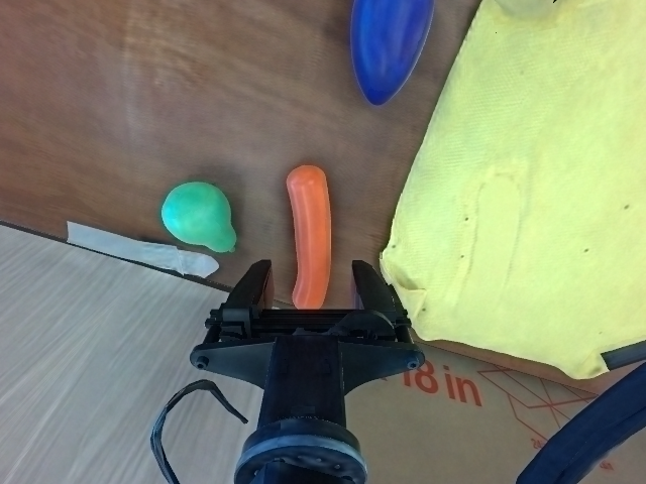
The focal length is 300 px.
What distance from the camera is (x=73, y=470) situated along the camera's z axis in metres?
0.13

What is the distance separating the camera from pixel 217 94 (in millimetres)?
182

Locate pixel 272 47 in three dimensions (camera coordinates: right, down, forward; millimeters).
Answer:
(-29, -111, 171)

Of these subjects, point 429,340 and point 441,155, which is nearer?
point 441,155

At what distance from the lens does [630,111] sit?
0.597ft

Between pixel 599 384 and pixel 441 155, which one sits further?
pixel 599 384

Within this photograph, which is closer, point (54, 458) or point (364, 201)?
point (54, 458)

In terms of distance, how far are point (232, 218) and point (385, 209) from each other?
111 mm

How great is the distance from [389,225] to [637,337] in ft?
0.83

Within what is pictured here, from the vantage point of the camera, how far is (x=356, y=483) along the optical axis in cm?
9.1

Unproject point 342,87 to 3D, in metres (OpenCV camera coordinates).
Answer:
(0.012, -0.093, 0.180)

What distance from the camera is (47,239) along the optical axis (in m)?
0.23

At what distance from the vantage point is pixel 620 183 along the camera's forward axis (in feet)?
0.67

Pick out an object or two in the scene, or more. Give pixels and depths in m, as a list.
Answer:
- green toy (187, 205): 0.175 m
- blue egg (382, 44): 0.139 m

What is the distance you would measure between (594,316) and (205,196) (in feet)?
1.06

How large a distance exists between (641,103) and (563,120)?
0.04m

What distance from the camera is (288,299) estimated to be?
0.25 metres

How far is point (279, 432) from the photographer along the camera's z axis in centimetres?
8.5
